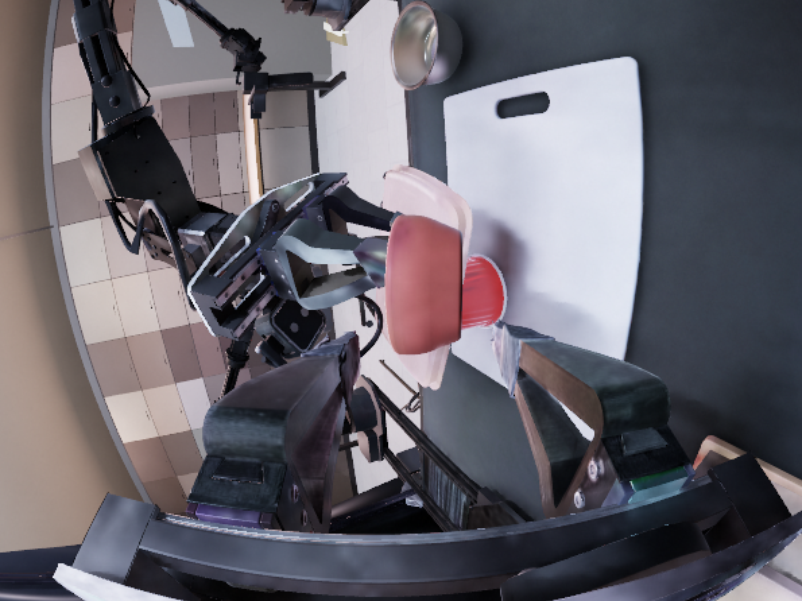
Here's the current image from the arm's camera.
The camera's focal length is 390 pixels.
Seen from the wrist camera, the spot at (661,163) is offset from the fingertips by 19 centimeters to the right.
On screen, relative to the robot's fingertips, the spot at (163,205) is higher.
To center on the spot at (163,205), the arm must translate left.
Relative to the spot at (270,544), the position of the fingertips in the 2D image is higher.
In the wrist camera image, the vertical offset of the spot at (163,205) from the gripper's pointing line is 2 centimeters up.
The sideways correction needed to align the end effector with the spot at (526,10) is 12 centimeters to the right.
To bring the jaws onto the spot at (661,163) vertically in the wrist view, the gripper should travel 6 centimeters up.
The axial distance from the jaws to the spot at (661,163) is 13 centimeters.
